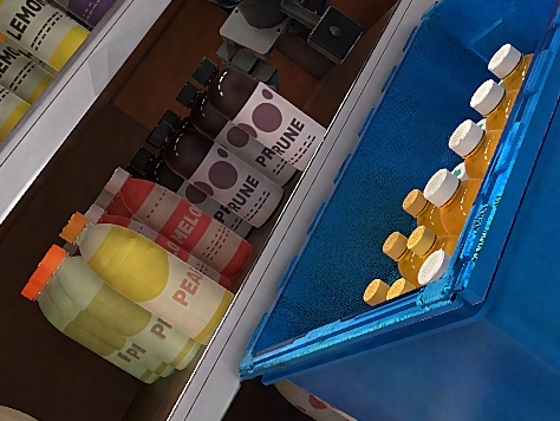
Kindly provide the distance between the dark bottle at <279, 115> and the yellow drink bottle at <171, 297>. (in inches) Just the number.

10.8

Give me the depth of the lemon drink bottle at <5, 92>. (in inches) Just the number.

40.3

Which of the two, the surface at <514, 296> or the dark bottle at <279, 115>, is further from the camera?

dark bottle at <279, 115>

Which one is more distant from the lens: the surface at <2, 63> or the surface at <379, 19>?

surface at <379, 19>

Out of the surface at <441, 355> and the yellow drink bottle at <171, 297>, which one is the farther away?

yellow drink bottle at <171, 297>

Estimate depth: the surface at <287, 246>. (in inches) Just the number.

38.8

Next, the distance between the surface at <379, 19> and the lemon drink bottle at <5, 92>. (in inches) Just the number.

24.0

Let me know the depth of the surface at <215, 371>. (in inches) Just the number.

35.6

